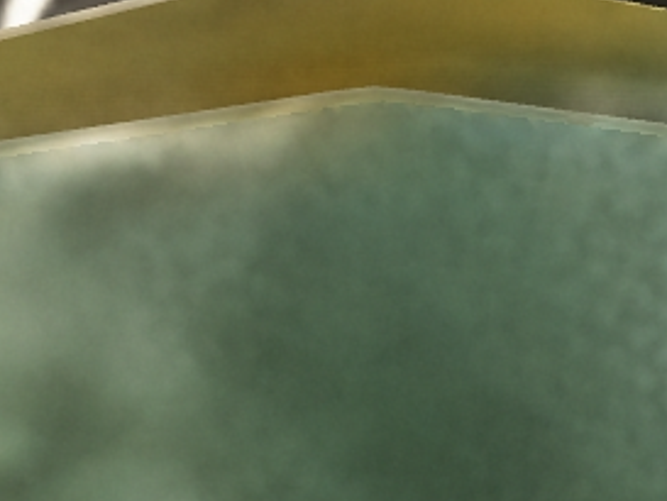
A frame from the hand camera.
**In this photo, does pixel (15, 380) lie less than 100 millimeters from the point the shot was taken from?**
Yes

**So how far away from us is pixel (357, 228) in this picture?**
~87 millimeters

**How far does pixel (492, 250) lie from the point of view of this shot?**
~88 millimeters

**Give the 3D distance separating pixel (228, 182) and pixel (492, 250).**
~16 millimeters

**Check whether the distance from the camera to pixel (247, 138) is below 200 millimeters.**
Yes

**How far is pixel (470, 120) from where the picture was taken?**
~89 millimeters

**Depth estimate for pixel (155, 211), please.**
~85 millimeters

